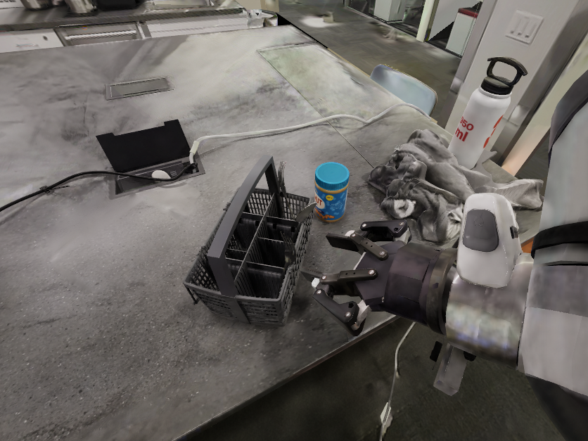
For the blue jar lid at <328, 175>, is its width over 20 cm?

no

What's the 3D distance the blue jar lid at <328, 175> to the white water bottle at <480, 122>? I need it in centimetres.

Estimated: 42.8 cm.

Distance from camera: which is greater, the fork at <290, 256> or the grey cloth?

The grey cloth, I'd say.

